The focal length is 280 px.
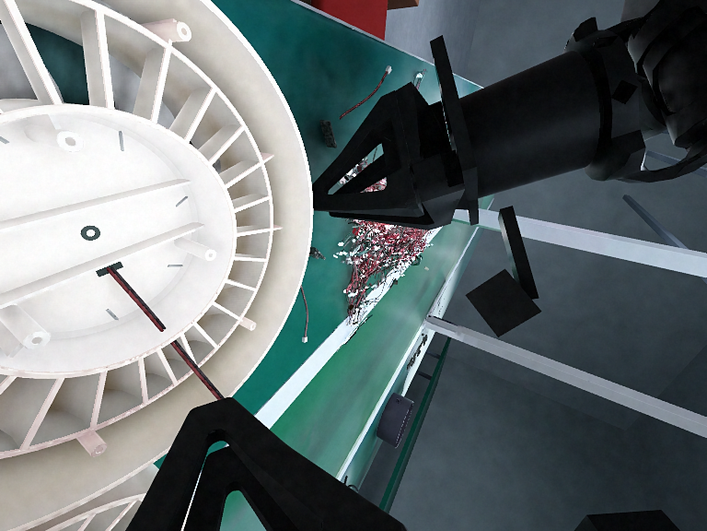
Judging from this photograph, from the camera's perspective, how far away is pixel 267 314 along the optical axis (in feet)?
0.468

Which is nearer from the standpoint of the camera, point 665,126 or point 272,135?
point 272,135

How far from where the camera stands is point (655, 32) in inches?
5.05

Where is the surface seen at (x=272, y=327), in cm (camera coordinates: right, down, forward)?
(-4.0, 3.1, 13.9)

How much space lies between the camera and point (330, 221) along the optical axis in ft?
0.882

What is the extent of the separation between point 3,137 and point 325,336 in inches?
11.66

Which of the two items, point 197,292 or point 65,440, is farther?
point 197,292

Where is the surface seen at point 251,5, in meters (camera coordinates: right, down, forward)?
(-0.051, -0.131, 0.141)

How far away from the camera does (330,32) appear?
0.195m

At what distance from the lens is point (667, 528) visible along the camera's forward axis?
0.246ft

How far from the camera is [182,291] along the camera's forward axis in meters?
0.123

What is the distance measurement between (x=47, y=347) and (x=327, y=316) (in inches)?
9.83

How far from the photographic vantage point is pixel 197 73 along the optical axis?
0.089 metres

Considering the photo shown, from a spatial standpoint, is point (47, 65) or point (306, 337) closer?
point (47, 65)

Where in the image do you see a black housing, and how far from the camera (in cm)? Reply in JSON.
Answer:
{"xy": [394, 410], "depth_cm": 82.9}

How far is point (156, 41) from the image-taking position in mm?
77

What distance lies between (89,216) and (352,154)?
0.126 m

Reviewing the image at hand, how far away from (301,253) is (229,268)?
0.114 ft
